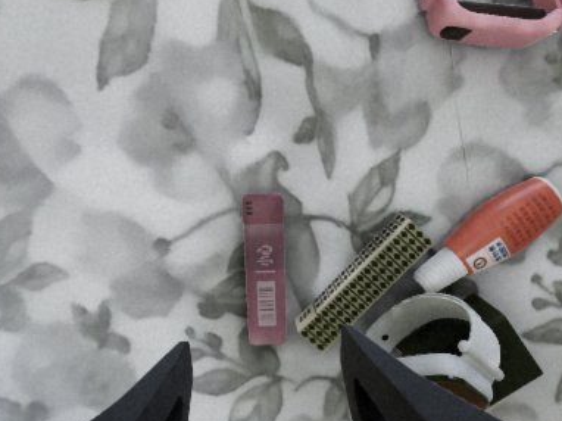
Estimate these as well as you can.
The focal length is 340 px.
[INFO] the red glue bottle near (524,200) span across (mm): 28
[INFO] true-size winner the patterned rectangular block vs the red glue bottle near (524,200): patterned rectangular block
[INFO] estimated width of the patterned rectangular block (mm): 22
